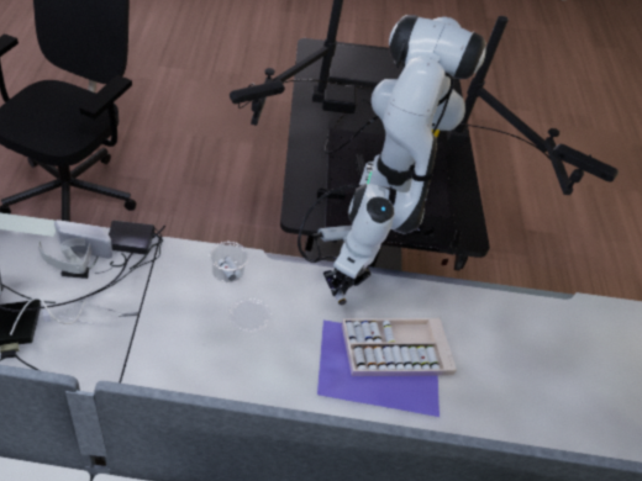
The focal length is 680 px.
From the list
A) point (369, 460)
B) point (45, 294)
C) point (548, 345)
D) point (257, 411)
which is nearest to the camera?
point (257, 411)

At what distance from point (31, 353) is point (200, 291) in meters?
0.520

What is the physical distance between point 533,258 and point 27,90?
243.4cm

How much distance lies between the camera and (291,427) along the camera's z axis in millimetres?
1317

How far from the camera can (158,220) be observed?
10.336 feet

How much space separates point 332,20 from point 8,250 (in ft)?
4.382

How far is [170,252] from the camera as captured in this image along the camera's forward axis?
207.2 cm

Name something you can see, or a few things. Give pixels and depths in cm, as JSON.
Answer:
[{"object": "light wooden tray", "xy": [406, 333], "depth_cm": 199.2}, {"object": "large power brick", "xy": [132, 239], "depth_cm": 203.9}, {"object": "purple sheet", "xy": [332, 369], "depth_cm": 186.7}, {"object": "headset", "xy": [68, 234], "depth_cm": 195.0}]

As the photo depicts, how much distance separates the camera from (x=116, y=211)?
3.147m

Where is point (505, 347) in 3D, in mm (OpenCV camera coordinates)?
(516, 310, 2024)

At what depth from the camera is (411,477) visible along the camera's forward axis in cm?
143.5

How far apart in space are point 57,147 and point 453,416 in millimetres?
1866

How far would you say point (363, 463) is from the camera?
4.604ft

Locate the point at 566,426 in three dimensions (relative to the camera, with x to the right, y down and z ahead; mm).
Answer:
(633, 494, 1872)

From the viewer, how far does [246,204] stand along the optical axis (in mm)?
3315

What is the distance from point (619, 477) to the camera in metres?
1.368

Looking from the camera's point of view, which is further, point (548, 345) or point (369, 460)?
point (548, 345)

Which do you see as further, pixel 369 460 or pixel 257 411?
pixel 369 460
